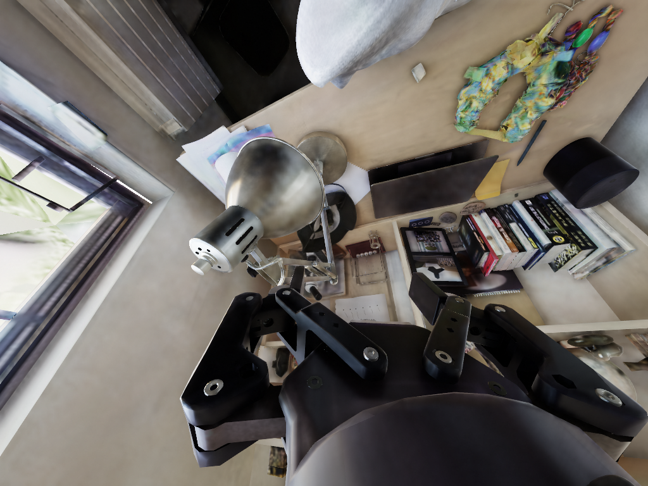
- Distance to the pale book at (590, 229) exceeds distance to the surface at (407, 62) by how much (millimeters)? Number only.
= 159
- Is the black cylindrical speaker at (596, 169) nearer to the point the photo was taken from than the silver desk lamp at (272, 182)?
= No.
- Compute the norm of the vector from the black cylindrical speaker at (596, 169) to the silver desk lamp at (272, 182). I need it in millimeters. Number only.
= 854
- How far off is the papers at (196, 150) from whoever took this picture (millimeters)? Number only.
= 625
- Do you think the surface at (495, 231) or the surface at (86, 444) is closer to the camera?
= surface at (86, 444)
- From the camera, how far is the dark grey laptop at (424, 178) (millimeters)? Number only.
= 615
- What's the distance to the surface at (40, 126) from the camera position (millimeters)? Number only.
= 554
- Depth to the surface at (192, 68), please. I need it in millimeters. Number only.
= 819
